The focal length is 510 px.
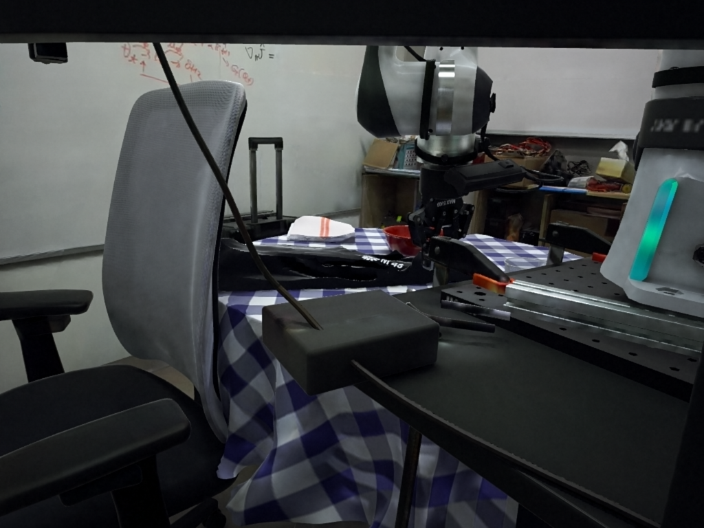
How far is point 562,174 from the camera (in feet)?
7.69

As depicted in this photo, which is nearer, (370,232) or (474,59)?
(474,59)

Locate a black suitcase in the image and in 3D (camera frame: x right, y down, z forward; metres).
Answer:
(261, 224), at (-0.370, -0.162, 2.077)

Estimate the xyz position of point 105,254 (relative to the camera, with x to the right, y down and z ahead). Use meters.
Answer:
(-0.525, -0.020, 1.080)

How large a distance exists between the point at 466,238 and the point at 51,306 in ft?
3.46

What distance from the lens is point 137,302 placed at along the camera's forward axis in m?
1.05

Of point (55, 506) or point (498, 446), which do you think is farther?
point (55, 506)

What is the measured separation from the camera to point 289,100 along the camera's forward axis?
243.6 centimetres

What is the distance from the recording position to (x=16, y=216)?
1651 millimetres

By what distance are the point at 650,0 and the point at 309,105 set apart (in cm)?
253.4

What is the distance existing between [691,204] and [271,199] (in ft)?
7.30

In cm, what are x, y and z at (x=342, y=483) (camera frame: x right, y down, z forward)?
(-1.5, 33.8, 78.1)

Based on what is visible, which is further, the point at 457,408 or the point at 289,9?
the point at 457,408

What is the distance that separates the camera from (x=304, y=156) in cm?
257.8

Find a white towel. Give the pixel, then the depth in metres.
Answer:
(314, 225), 1.402 metres

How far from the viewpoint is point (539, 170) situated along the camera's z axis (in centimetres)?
247.6

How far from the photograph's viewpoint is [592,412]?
28.3cm

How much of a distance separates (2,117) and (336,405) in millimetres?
1494

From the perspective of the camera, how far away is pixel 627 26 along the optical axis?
13.2cm

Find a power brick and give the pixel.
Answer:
(317, 359)
